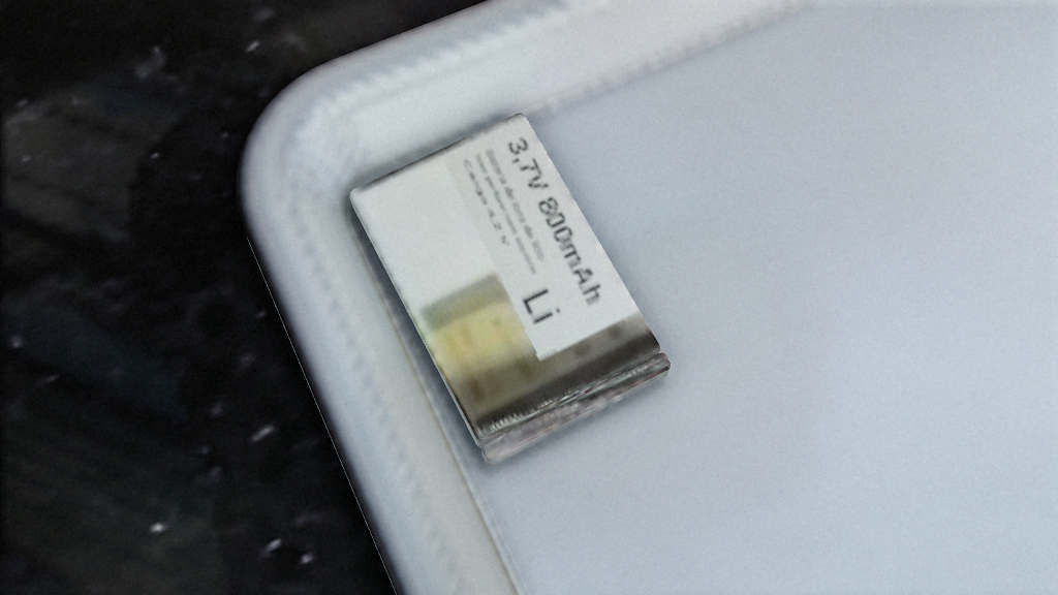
Guess the length of the phone battery seen at x=495, y=195. Round it. Tell me briefly.
Estimated 0.05 metres.
What gripper opening do I need for the phone battery seen at x=495, y=195? Round it. Tell me briefly.
Roughly 0.03 metres.
depth from camera for the phone battery seen at x=495, y=195
Round it. Tell me briefly.
The camera is 0.20 metres from the phone battery seen at x=495, y=195.
